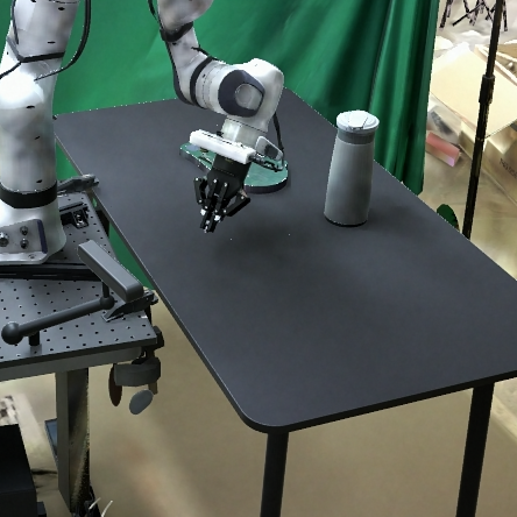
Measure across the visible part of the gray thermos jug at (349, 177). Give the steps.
Real size ≈ 9.0 cm
Opposite edges: (329, 175), (372, 180)
Size in pixels = sqrt((372 - 329)^2 + (180 - 175)^2) = 43 px
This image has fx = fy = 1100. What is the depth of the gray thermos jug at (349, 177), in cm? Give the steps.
Depth = focal length * real size / size in pixels = 1100 * 9.0 / 43 = 230.2 cm
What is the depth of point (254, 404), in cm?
185.7
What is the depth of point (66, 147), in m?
2.681
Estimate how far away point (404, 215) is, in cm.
241.9
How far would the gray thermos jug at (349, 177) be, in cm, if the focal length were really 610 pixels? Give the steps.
Depth = focal length * real size / size in pixels = 610 * 9.0 / 43 = 127.7 cm
